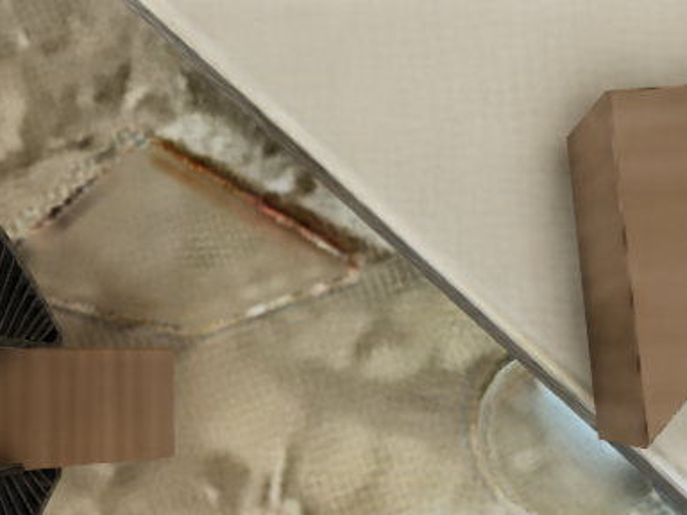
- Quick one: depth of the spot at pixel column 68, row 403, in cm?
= 17.6
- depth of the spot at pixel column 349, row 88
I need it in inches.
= 5.9
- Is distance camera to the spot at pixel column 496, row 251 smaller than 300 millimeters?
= Yep
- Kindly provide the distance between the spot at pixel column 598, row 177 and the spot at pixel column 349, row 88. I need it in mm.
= 45
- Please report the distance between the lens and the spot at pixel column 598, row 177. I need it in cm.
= 13.1
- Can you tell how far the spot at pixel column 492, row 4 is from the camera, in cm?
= 15.3
